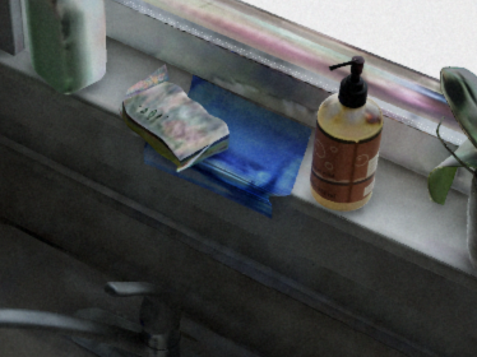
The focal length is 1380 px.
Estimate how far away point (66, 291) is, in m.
1.697
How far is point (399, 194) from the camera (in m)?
1.440
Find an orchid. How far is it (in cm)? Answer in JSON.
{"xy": [473, 120], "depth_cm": 128.9}
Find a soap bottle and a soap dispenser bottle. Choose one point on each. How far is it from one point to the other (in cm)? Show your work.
Soap bottle: at (361, 126), depth ≈ 134.7 cm
Soap dispenser bottle: at (74, 60), depth ≈ 153.1 cm
Gap across the image ≈ 29.3 cm
Depth gap = 153.1 − 134.7 = 18.4 cm
Straight-line distance = √(gap across the image² + depth gap²) = √(29.3² + 18.4²) = 34.6 cm
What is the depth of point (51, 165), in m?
1.738
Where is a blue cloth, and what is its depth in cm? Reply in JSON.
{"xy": [263, 149], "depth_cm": 149.3}
